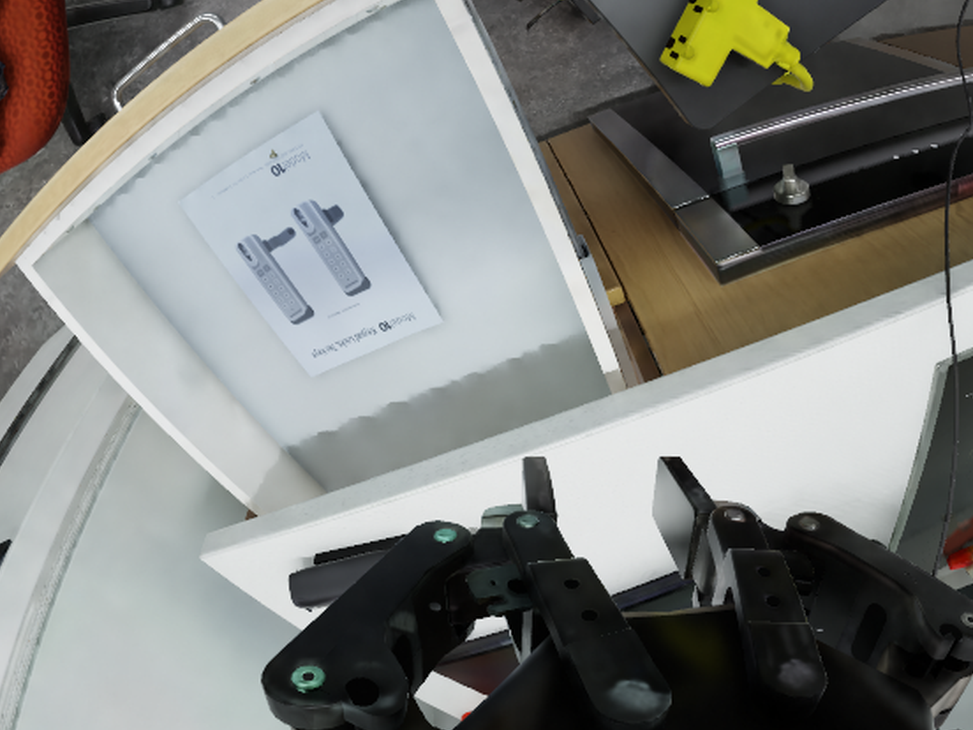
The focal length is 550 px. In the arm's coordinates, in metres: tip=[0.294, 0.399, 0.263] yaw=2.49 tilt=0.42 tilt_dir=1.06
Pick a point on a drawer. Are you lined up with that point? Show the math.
Drawer: pixel (423, 120)
Spot straight below the gripper: (515, 165)
Offset right in the picture: about -0.070 m
Offset up in the picture: about 0.039 m
Picture right, in the arm's axes = (cos(yaw), sin(yaw)) = (cos(2.49), sin(2.49)) = (-0.795, 0.606)
Picture up, in the arm's axes = (-sin(yaw), cos(yaw)) = (-0.606, -0.795)
Move = offset right * picture right + offset up * picture up = -0.070 * (-0.795, 0.606) + 0.039 * (-0.606, -0.795) = (0.032, -0.073) m
New position = tip + move = (0.294, 0.399) + (0.032, -0.073) = (0.326, 0.326) m
Distance to move = sqrt(0.032^2 + (-0.073)^2) = 0.080 m
Lined up (within 0.02 m)? 0.080 >= 0.02, so no
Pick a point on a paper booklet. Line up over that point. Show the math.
Paper booklet: pixel (314, 214)
Spot straight below the gripper: (515, 165)
Offset right in the picture: about -0.164 m
Offset up in the picture: about -0.032 m
Picture right, in the arm's axes = (cos(yaw), sin(yaw)) = (cos(2.49), sin(2.49)) = (-0.795, 0.606)
Picture up, in the arm's axes = (-sin(yaw), cos(yaw)) = (-0.606, -0.795)
Move = offset right * picture right + offset up * picture up = -0.164 * (-0.795, 0.606) + (-0.032) * (-0.606, -0.795) = (0.150, -0.074) m
New position = tip + move = (0.294, 0.399) + (0.150, -0.074) = (0.444, 0.325) m
Distance to move = sqrt(0.150^2 + (-0.074)^2) = 0.167 m
Lined up already (within 0.02 m)? 0.167 >= 0.02, so no
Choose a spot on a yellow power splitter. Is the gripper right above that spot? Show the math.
Yellow power splitter: pixel (704, 36)
Spot straight below the gripper: (515, 165)
Offset right in the picture: about 0.117 m
Offset up in the picture: about 0.120 m
Picture right, in the arm's axes = (cos(yaw), sin(yaw)) = (cos(2.49), sin(2.49)) = (-0.795, 0.606)
Picture up, in the arm's axes = (-sin(yaw), cos(yaw)) = (-0.606, -0.795)
Move = offset right * picture right + offset up * picture up = 0.117 * (-0.795, 0.606) + 0.120 * (-0.606, -0.795) = (-0.166, -0.024) m
New position = tip + move = (0.294, 0.399) + (-0.166, -0.024) = (0.128, 0.375) m
Distance to move = sqrt((-0.166)^2 + (-0.024)^2) = 0.168 m
Lined up (within 0.02 m)? 0.168 >= 0.02, so no
